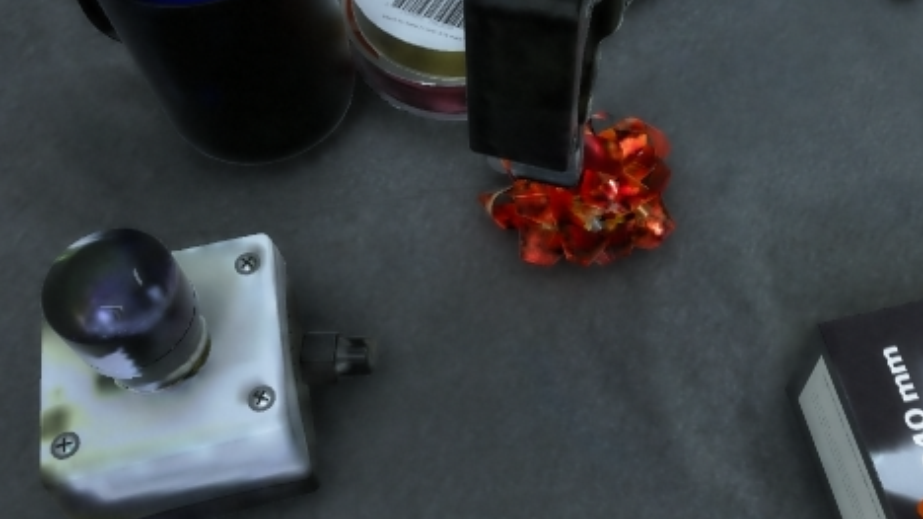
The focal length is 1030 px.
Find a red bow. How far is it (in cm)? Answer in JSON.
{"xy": [624, 200], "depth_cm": 39.1}
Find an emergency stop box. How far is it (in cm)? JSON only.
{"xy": [190, 421], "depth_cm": 31.2}
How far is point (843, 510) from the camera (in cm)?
34.4
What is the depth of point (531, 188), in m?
0.390
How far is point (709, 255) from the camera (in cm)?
41.2
